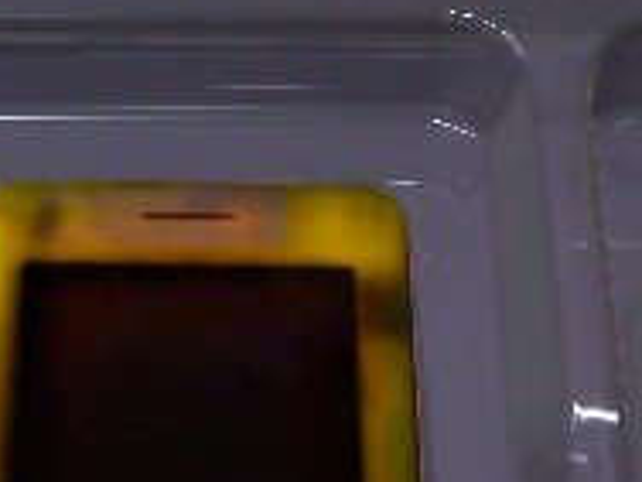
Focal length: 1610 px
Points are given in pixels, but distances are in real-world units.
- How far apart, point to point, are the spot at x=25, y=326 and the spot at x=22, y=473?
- Roughly 0.7 inches
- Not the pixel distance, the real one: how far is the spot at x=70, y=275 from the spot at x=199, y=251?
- Roughly 0.6 inches
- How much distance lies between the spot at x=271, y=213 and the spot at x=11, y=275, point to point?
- Roughly 1.3 inches
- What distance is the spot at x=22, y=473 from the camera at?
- Roughly 7.3 inches
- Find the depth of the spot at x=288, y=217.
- Roughly 8.0 inches
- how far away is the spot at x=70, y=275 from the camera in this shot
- Roughly 7.7 inches
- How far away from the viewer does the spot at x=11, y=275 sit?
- Roughly 7.7 inches
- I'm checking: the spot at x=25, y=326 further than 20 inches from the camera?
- No
